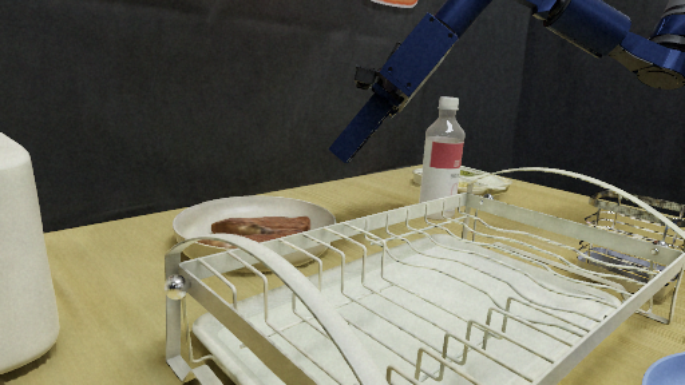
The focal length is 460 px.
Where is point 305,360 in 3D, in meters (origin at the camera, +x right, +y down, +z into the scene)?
(-0.030, 0.138, 0.377)

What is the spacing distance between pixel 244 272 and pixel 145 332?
5.64 inches

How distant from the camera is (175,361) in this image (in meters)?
0.371

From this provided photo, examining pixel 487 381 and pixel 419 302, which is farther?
pixel 419 302

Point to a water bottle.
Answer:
(444,165)

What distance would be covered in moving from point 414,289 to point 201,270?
23.4 cm

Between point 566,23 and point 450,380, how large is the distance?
0.480 m

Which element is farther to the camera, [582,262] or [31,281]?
[582,262]

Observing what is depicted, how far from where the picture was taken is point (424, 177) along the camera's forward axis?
74.8cm

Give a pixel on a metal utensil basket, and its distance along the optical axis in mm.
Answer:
(622,210), 516 mm

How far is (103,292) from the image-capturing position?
47.6 cm

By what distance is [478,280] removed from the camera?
526mm

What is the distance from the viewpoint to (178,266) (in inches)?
14.03

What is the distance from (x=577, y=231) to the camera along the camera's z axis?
515 millimetres

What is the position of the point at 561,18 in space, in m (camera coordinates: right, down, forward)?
(0.281, -0.225, 0.589)

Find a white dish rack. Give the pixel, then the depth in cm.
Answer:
[282,364], 25.7 cm

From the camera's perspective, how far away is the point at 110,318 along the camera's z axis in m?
0.430

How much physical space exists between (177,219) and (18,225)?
0.277m

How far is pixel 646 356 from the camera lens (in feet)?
1.365

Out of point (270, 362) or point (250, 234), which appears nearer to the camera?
point (270, 362)
